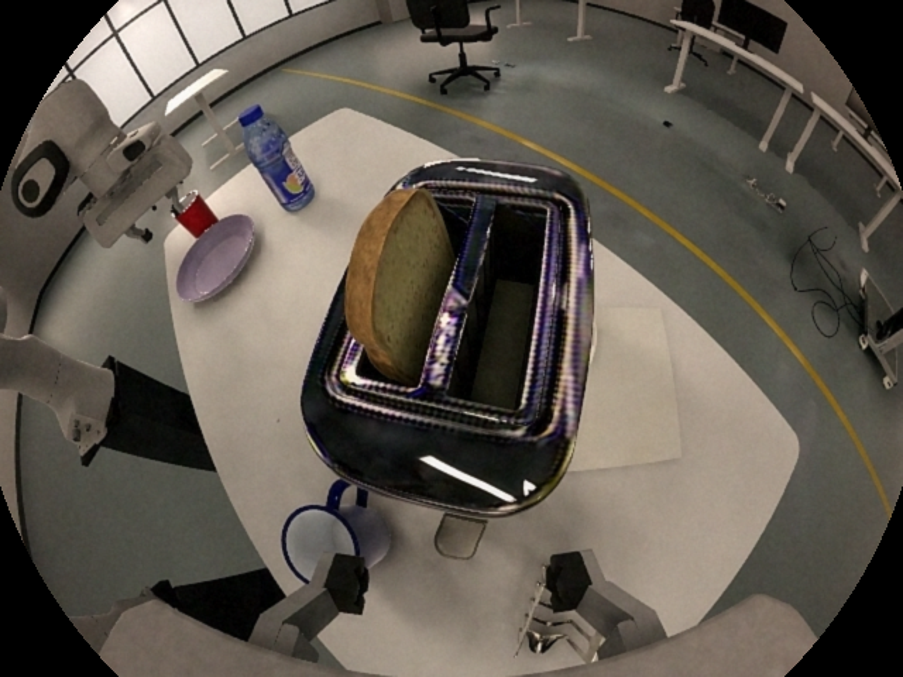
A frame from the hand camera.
required fingertip move to reach the metal utensil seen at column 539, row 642 ... Right by 8.5 centimeters / down by 24.1 centimeters / forward by 5.8 centimeters
side shift to align with point column 635, row 385 ... Right by 20.6 centimeters
remaining stroke from the fingertips to the toaster seen at column 387, row 437 ... 6.5 centimeters
point column 683, row 543 from gripper fingertips ... 32.5 centimeters
the toaster seen at column 387, row 437 L-R distance from jaws ... Left by 3.4 centimeters
point column 690, row 357 offset from gripper (L/R) ... Right by 29.5 centimeters
distance camera to point column 635, row 385 ... 32.7 centimeters
